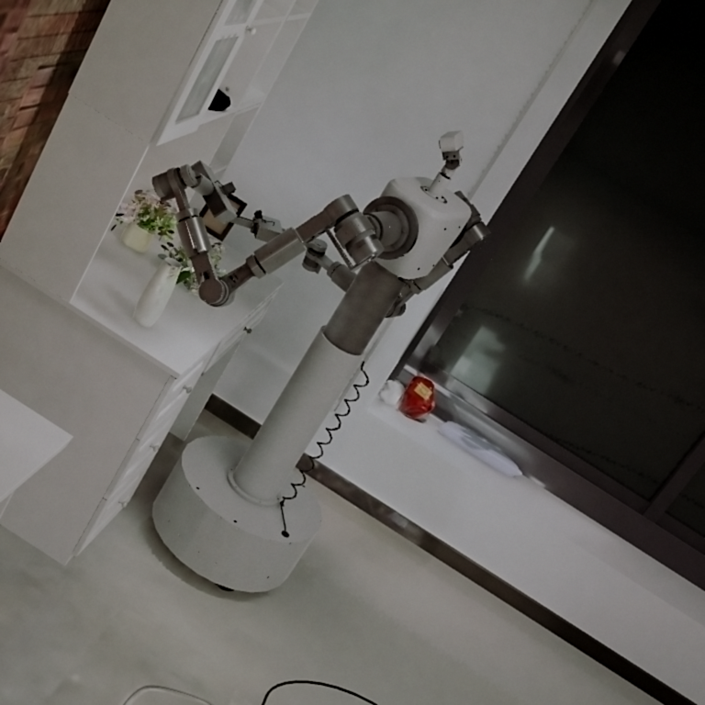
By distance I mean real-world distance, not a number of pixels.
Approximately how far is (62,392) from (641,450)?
2.42 meters

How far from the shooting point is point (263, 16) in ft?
10.86

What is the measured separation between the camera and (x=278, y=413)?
3.61 m

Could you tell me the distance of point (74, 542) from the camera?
3412 millimetres

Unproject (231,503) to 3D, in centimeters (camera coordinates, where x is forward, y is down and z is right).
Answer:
(364.2, 47.2, -37.7)

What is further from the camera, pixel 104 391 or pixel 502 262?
pixel 502 262

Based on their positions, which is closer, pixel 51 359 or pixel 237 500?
pixel 51 359

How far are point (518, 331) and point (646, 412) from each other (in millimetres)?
597

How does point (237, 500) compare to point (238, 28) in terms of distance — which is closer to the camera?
point (238, 28)

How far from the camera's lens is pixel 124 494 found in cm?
358.0

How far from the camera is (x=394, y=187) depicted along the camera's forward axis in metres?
3.24

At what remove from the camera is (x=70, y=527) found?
3399 mm

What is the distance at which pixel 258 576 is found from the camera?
12.021 ft

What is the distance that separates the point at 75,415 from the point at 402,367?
175.4 centimetres

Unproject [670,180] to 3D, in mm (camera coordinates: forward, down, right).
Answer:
(4309, -636, 1175)

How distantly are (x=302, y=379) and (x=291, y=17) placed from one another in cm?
110.3

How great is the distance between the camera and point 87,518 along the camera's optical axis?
3.38 meters

